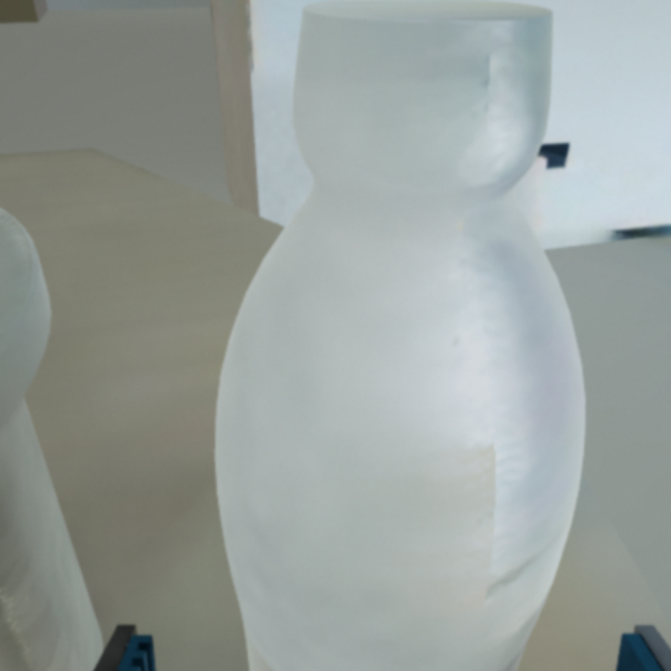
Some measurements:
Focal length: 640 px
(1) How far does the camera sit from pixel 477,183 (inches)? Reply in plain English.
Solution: From the viewpoint of this photo, pixel 477,183 is 2.9 inches away.
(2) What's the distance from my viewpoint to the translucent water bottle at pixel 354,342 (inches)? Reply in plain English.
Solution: The estimated depth of the translucent water bottle at pixel 354,342 from the camera is 3.1 inches.
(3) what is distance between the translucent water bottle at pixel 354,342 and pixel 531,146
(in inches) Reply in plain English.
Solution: The vector from the translucent water bottle at pixel 354,342 to pixel 531,146 has a length of 1.2 inches.
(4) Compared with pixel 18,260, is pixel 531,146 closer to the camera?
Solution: yes
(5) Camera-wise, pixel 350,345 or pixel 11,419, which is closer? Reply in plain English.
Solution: Measured from the camera, the closer of pixel 350,345 and pixel 11,419 is pixel 350,345.
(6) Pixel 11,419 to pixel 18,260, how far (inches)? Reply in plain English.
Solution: A straight line from pixel 11,419 to pixel 18,260 would be 1.6 inches long.
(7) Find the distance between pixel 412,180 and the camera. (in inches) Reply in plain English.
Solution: The depth of pixel 412,180 is 2.9 inches.
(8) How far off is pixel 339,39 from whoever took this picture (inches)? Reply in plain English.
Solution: The distance between the camera and pixel 339,39 comes out to 2.8 inches.
